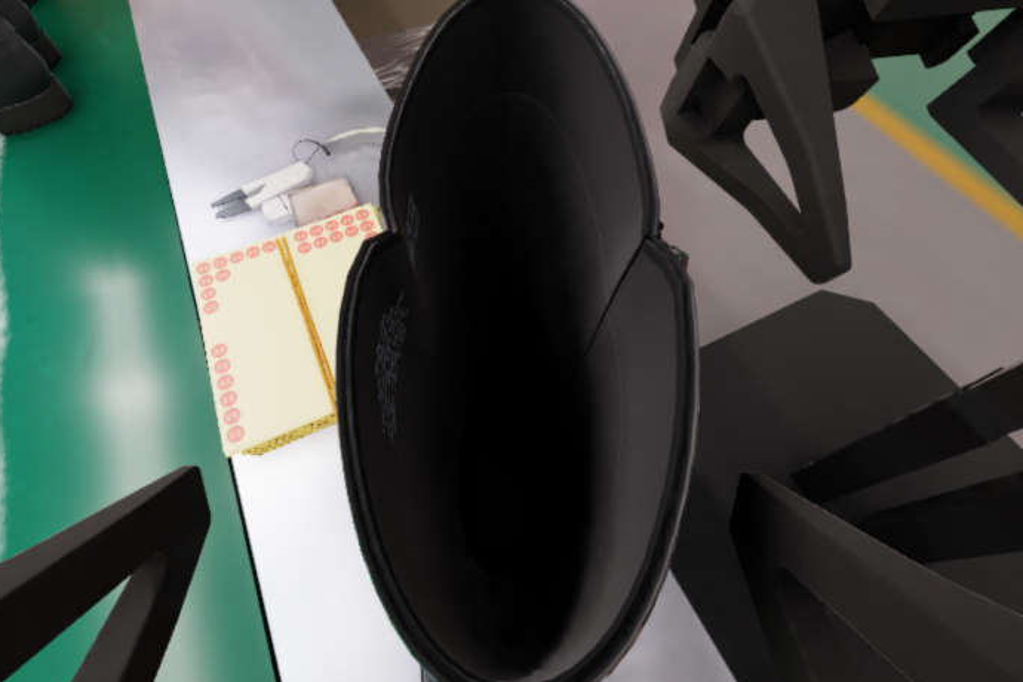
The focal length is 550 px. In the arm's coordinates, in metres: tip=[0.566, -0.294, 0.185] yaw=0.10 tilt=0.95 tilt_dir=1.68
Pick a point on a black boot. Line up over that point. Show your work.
Black boot: at (575, 399)
Where the gripper would land: (485, 580)
Offset right in the image ≈ 0.032 m
Offset up in the image ≈ 0.039 m
Image right, in the arm's axes = (cos(yaw), sin(yaw)) = (cos(0.10), sin(0.10)) = (0.995, 0.100)
Image up, in the arm's axes = (-sin(yaw), cos(yaw)) = (-0.100, 0.995)
Move = offset right × image right + offset up × image up = 0.032 × (0.995, 0.100) + 0.039 × (-0.100, 0.995) = (0.028, 0.042) m
Target = tip + move = (0.566, -0.294) + (0.028, 0.042) = (0.594, -0.252) m
Distance to move = √(0.028² + 0.042²) = 0.050 m
Lined up before moving (within 0.02 m)? 0.050 ≥ 0.02, so no
